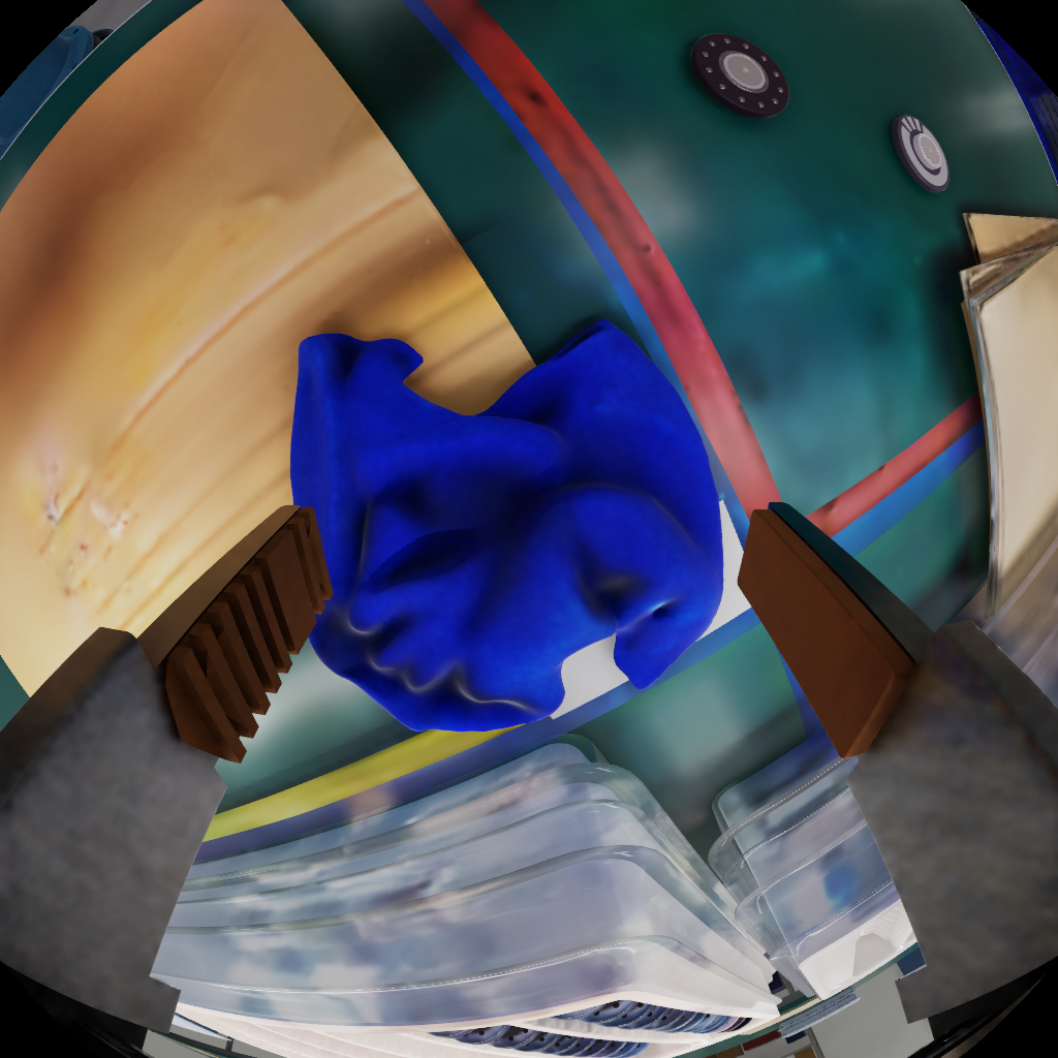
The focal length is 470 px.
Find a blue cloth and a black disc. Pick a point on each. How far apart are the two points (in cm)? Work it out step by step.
Blue cloth: at (621, 510), depth ≈ 11.0 cm
Black disc: at (736, 59), depth ≈ 10.0 cm
Offset in the image plane ≈ 18.1 cm
Depth offset = 11.0 - 10.0 = 1.0 cm
Distance = √(offset in the image plane² + depth offset²) = √(18.1² + 1.0²) = 18.1 cm
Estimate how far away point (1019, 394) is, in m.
0.136
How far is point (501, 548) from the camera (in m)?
0.113
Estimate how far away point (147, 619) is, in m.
0.151
